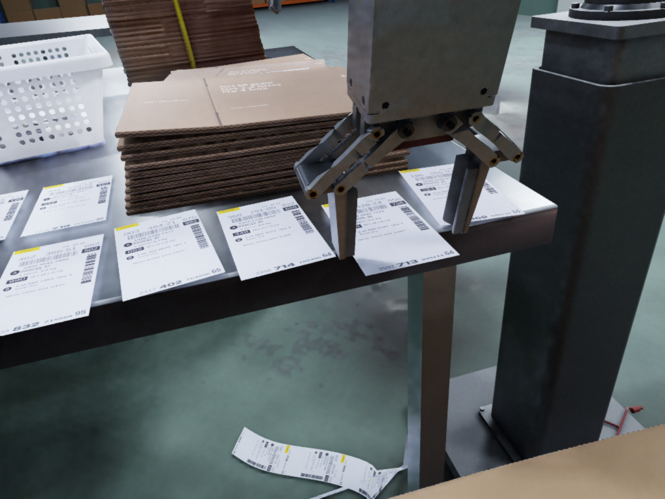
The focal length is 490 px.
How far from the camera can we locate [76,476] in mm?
1116

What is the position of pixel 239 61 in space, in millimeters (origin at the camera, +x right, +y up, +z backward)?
(-209, 421, -1101)

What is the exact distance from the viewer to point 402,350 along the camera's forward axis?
1388 mm

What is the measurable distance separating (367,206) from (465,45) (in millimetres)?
218

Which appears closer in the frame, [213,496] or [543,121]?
[543,121]

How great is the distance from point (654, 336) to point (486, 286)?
47.9 centimetres

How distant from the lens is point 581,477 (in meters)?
0.419

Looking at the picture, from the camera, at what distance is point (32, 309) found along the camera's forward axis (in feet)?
1.185

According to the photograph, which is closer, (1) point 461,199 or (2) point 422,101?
(2) point 422,101

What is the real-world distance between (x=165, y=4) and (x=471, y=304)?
116.0cm

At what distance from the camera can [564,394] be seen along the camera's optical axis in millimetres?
873

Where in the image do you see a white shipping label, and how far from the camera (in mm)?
[402, 240], 406 mm

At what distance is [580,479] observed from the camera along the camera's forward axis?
41.8 cm

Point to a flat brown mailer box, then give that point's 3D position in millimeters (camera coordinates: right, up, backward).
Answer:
[325, 97], at (-9, 175, -567)

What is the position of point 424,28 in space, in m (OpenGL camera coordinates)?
(0.047, 0.112, -0.249)

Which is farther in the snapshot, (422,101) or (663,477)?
(663,477)

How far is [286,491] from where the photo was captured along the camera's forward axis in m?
1.045

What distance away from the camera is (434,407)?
64.7 centimetres

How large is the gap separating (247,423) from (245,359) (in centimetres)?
23.2

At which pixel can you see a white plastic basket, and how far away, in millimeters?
(89,86), 652 millimeters
